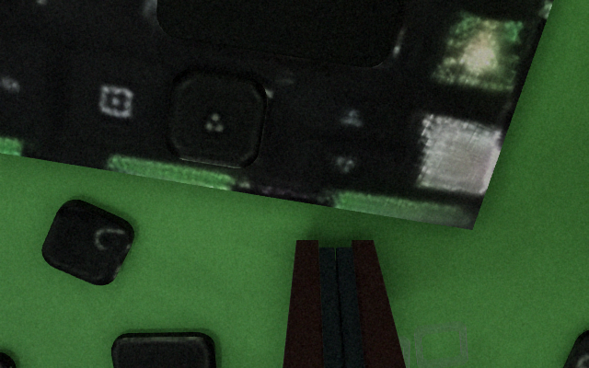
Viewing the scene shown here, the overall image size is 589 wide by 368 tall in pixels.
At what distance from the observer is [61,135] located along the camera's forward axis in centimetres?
11.9

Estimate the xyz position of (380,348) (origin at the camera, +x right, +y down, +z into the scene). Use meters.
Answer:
(0.014, 0.027, 0.105)

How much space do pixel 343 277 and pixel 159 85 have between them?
4.8 centimetres

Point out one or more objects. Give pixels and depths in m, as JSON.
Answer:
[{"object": "keyboard key", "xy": [194, 124], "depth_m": 0.115}]

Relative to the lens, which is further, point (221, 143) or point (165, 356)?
point (165, 356)

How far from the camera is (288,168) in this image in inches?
4.78

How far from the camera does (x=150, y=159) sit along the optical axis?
0.396 ft

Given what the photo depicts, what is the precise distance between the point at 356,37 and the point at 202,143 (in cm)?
3.3

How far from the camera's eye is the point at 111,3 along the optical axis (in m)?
0.109

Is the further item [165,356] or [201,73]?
[165,356]

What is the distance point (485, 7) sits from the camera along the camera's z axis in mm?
110

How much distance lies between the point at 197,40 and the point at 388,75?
34 mm

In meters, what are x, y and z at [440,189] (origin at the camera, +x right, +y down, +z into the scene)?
(0.028, 0.001, 0.123)

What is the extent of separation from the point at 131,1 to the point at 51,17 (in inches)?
0.54

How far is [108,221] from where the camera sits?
12.9cm

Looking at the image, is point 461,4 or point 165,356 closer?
point 461,4

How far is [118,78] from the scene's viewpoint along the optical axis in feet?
0.376

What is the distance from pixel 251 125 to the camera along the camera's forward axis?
115 millimetres
